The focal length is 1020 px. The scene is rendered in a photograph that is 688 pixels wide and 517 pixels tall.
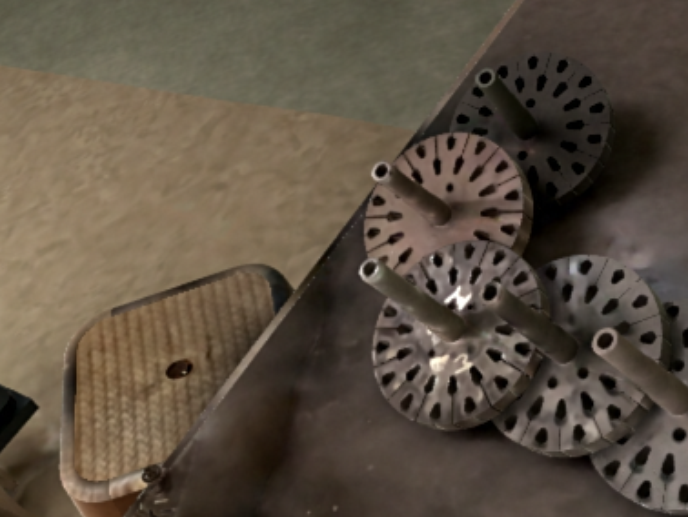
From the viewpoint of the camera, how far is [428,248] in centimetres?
71.8

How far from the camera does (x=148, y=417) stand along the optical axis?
3.534 feet

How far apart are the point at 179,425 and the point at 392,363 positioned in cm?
44.3

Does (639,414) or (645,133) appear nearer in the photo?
(639,414)

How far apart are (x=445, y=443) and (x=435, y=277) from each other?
11.2cm

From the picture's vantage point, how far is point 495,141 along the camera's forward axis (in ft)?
2.53

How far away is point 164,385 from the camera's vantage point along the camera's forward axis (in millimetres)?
1101

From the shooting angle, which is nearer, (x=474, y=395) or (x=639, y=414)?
(x=639, y=414)

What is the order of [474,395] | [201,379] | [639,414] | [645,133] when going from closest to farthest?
[639,414]
[474,395]
[645,133]
[201,379]

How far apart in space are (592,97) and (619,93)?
9.0 cm

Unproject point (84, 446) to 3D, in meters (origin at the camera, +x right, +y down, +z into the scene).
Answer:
(-0.266, 0.195, 1.076)

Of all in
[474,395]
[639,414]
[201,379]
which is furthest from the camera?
[201,379]

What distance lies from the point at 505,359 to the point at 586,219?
16.7 cm

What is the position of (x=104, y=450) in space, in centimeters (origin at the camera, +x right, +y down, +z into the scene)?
(-24.3, 19.7, 106.5)

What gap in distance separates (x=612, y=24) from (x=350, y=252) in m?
0.32

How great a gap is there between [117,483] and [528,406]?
549 mm

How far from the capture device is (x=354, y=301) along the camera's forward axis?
752mm

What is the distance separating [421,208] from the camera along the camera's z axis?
27.19 inches

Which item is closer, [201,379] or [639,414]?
[639,414]

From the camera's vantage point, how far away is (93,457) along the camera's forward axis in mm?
1063

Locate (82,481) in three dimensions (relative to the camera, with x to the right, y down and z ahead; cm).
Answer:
(-26.0, 22.3, 104.4)

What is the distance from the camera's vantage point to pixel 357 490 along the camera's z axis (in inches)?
25.22

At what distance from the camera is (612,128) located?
73.6 cm
